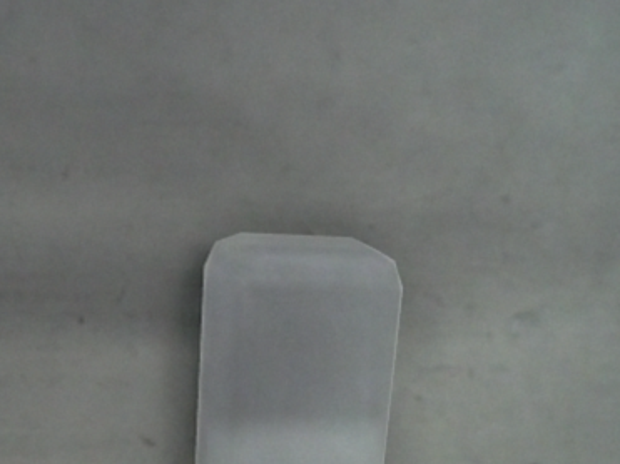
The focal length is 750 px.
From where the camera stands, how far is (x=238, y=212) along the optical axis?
0.570 ft

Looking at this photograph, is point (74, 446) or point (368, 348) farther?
point (74, 446)

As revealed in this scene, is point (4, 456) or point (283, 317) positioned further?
point (4, 456)

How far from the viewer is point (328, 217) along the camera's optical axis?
17.7 cm

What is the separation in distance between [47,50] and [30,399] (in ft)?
0.27

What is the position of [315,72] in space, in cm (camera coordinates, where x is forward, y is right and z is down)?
(17.3, 0.0, -3.5)

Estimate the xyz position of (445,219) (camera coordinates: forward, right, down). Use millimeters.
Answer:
(181, 30, -2)

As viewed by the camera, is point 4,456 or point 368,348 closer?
point 368,348

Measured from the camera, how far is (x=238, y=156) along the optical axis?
0.17 metres

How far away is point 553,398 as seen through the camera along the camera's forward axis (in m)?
0.19

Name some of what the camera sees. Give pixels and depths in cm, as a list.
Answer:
- whitish box (330, 408): 14.8 cm

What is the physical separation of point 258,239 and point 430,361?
0.189 feet

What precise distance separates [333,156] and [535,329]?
0.07 m

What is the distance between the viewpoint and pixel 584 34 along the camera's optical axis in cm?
18.1

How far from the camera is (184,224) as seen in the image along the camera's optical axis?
172mm

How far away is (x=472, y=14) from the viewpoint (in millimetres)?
176

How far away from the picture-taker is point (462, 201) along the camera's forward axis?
18.1 centimetres

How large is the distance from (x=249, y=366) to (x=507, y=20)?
9.5cm
